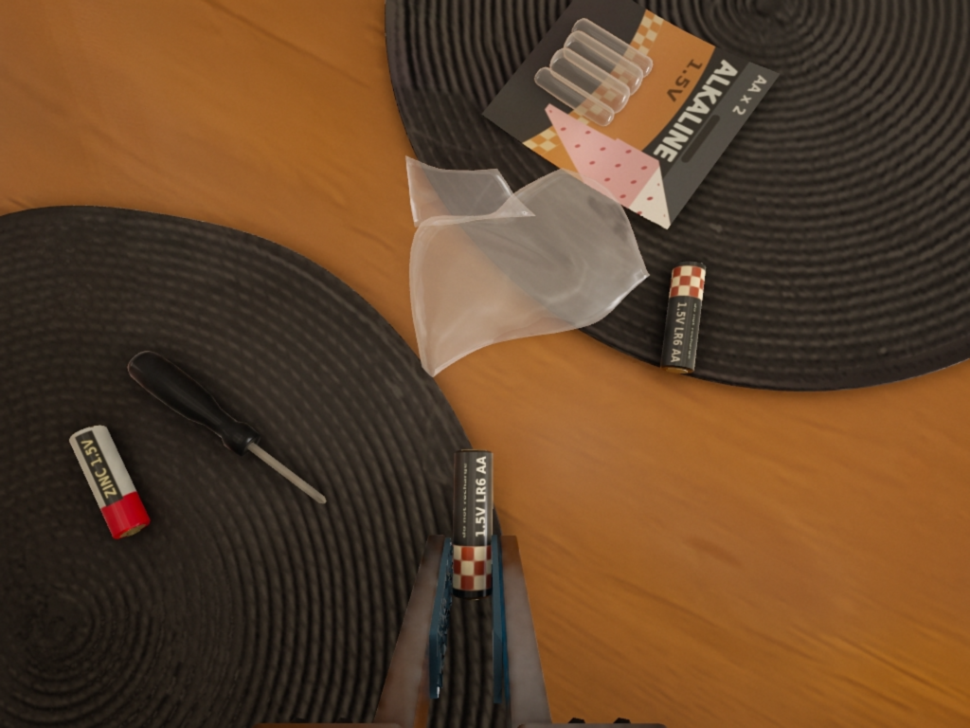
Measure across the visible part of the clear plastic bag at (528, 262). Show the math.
True size ≈ 10.7 cm
Edges: (409, 266), (642, 259)
Apparent size = √((642 − 409)² + (266 − 259)²) = 233 px
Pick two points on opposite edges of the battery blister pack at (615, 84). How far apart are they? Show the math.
True size ≈ 10.7 cm
Edges: (545, 35), (719, 157)
Apparent size = √((719 − 545)² + (157 − 35)²) = 213 px
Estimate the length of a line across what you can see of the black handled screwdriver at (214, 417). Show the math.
True size ≈ 10.6 cm
Edges: (133, 357), (325, 501)
Apparent size = √((325 − 133)² + (501 − 357)²) = 240 px
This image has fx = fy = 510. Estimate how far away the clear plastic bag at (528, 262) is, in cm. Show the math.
Depth = focal length × true size / apparent size = 510 × 10.7 / 233 = 23.4 cm
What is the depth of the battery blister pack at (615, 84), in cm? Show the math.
Depth = focal length × true size / apparent size = 510 × 10.7 / 213 = 25.6 cm
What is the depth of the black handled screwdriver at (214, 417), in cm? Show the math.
Depth = focal length × true size / apparent size = 510 × 10.6 / 240 = 22.5 cm
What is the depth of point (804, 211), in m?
0.24
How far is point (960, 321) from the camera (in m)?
0.23
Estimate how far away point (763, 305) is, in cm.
23.5
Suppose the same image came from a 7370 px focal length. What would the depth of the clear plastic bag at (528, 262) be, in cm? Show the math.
Depth = focal length × true size / apparent size = 7370 × 10.7 / 233 = 338.5 cm
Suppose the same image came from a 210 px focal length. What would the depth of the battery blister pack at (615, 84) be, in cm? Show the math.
Depth = focal length × true size / apparent size = 210 × 10.7 / 213 = 10.5 cm
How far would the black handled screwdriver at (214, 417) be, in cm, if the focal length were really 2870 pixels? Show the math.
Depth = focal length × true size / apparent size = 2870 × 10.6 / 240 = 126.8 cm
